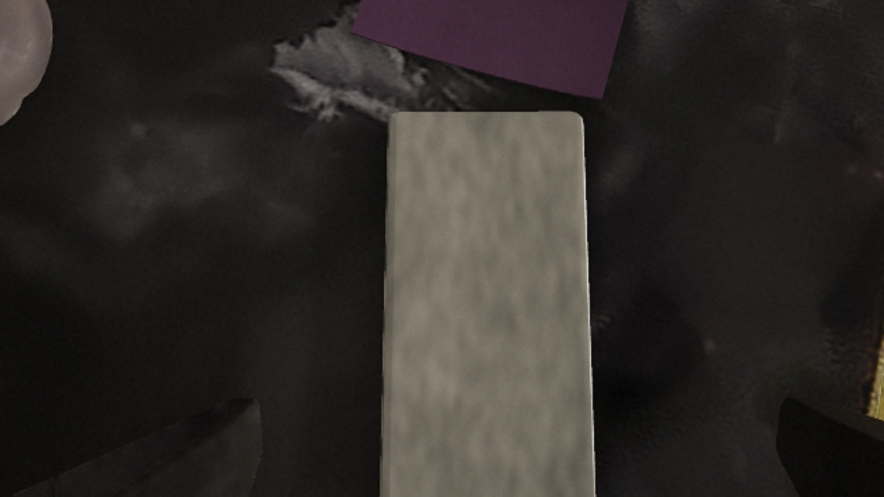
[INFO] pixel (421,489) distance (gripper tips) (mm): 54
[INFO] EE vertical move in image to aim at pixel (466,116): up
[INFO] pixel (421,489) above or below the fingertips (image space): below
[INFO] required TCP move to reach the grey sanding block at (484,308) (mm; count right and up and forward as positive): (-3, +4, +53)
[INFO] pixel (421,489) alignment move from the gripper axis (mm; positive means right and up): (-18, -36)
